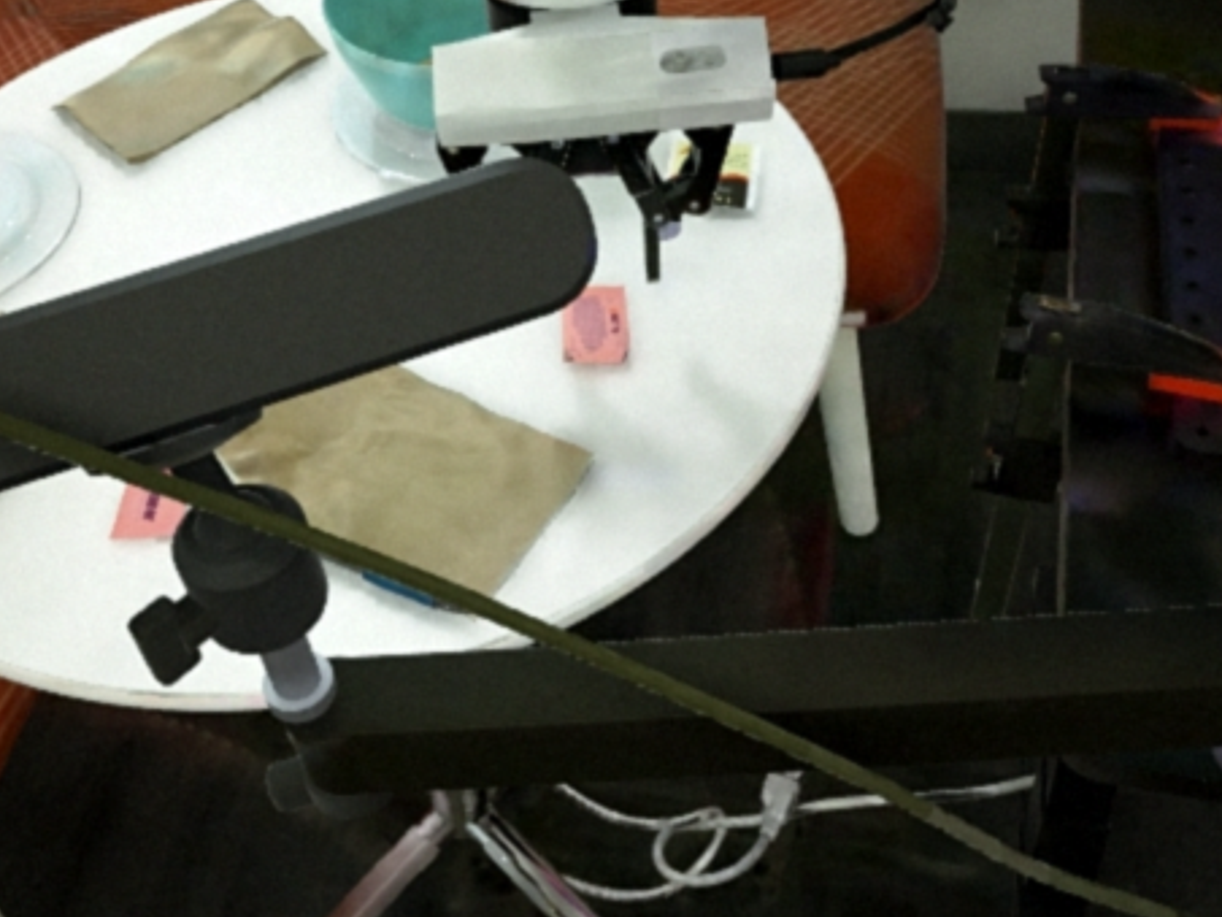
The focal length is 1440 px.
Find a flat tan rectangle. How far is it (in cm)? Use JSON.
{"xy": [187, 60], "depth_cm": 96.7}
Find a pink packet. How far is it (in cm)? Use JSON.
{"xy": [601, 344], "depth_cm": 75.9}
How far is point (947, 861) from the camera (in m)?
1.330
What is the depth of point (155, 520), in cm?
69.9
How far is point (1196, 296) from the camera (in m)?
0.726
